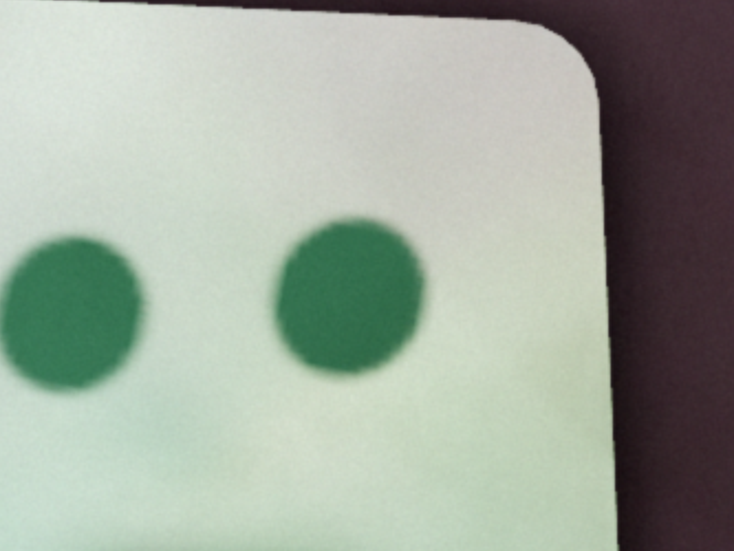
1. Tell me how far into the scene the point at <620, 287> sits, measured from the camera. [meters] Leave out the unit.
0.150
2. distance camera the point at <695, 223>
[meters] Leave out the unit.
0.153
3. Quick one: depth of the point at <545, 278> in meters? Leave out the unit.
0.136
